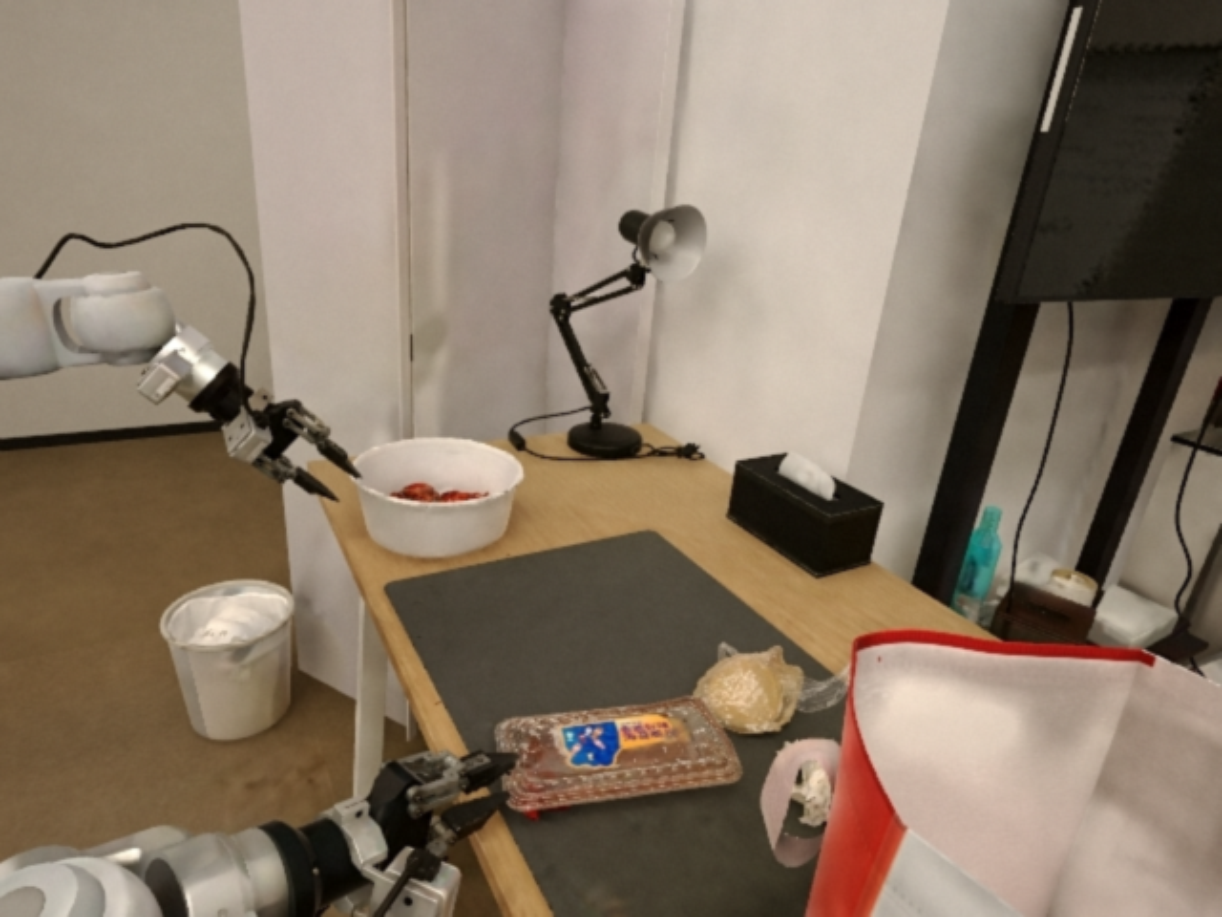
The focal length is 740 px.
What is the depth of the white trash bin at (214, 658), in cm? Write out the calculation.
True size: about 34.7 cm
Edges: (227, 580), (227, 739)
Size in pixels = 739 - 580 = 159 px
Depth = focal length * true size / size in pixels = 740 * 34.7 / 159 = 161.5 cm
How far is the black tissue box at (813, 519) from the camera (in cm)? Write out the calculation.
True size: about 23.1 cm
Edges: (733, 473), (872, 553)
Size in pixels = sqrt((872 - 733)^2 + (553 - 473)^2) = 160 px
Depth = focal length * true size / size in pixels = 740 * 23.1 / 160 = 106.8 cm
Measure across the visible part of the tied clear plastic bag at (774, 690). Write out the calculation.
True size: about 15.8 cm
Edges: (696, 685), (843, 695)
Size in pixels = sqrt((843 - 696)^2 + (695 - 685)^2) = 147 px
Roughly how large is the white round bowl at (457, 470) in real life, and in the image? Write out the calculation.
True size: about 20.3 cm
Edges: (358, 497), (513, 497)
Size in pixels = 513 - 358 = 155 px
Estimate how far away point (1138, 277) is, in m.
0.91
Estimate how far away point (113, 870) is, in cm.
37.7
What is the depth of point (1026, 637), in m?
1.08
